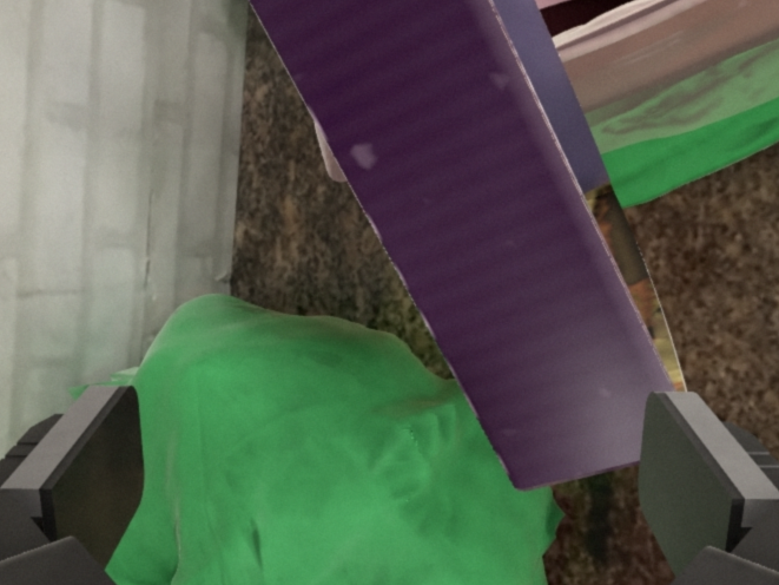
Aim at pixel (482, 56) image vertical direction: Up
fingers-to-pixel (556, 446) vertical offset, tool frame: 0.040 m down
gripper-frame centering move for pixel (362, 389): 0.020 m left; 0.158 m down
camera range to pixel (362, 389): 0.567 m
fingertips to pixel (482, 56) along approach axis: 0.067 m
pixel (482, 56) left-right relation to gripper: Right
